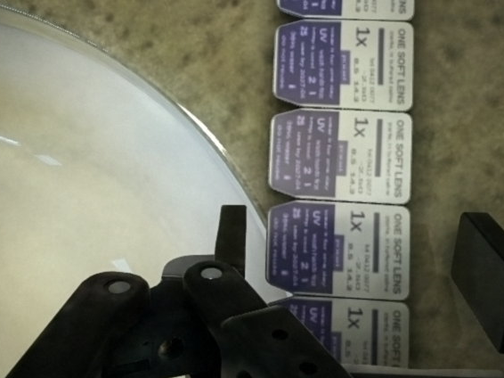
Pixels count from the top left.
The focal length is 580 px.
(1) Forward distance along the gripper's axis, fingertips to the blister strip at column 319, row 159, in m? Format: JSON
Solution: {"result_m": 0.017}
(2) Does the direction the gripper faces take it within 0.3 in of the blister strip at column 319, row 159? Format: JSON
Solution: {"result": false}
